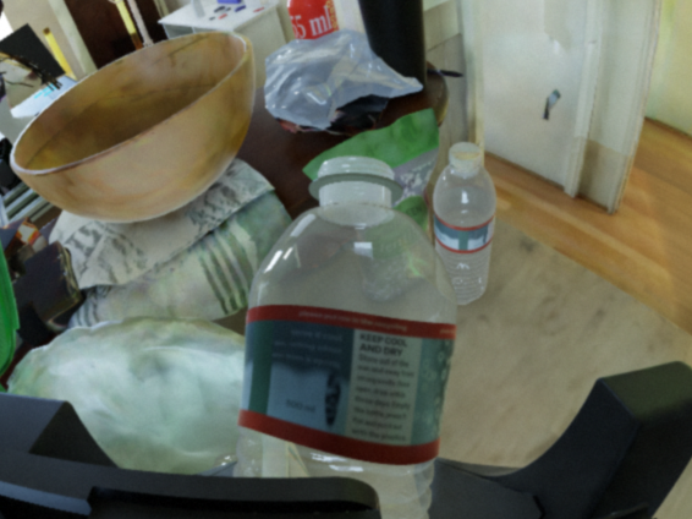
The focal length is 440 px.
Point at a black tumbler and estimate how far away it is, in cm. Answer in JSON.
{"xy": [388, 26], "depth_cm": 45.8}
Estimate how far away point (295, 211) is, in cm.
42.9
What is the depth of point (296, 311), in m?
0.122
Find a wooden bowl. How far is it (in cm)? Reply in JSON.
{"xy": [201, 115], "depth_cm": 33.5}
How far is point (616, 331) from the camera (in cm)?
40.3
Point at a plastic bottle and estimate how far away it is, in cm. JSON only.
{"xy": [309, 337], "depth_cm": 11.9}
